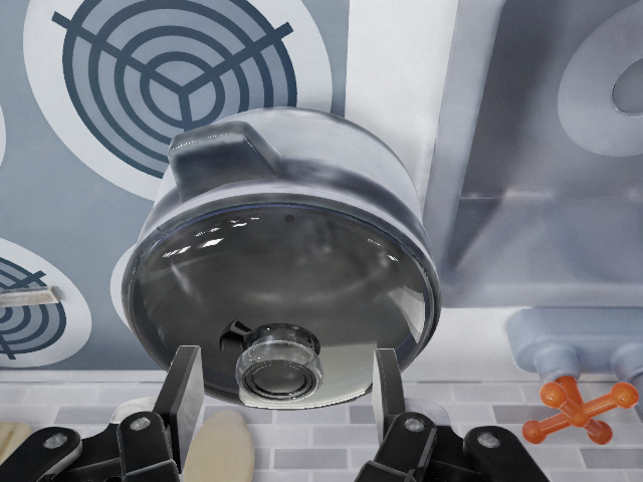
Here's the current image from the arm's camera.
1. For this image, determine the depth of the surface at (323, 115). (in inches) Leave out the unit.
8.3
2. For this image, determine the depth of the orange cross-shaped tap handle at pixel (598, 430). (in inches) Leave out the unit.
10.9
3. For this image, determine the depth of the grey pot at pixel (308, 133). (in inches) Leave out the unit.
7.9
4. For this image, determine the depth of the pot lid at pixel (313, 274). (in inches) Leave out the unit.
6.9
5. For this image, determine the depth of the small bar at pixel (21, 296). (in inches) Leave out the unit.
11.4
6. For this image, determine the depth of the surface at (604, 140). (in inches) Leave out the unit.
12.2
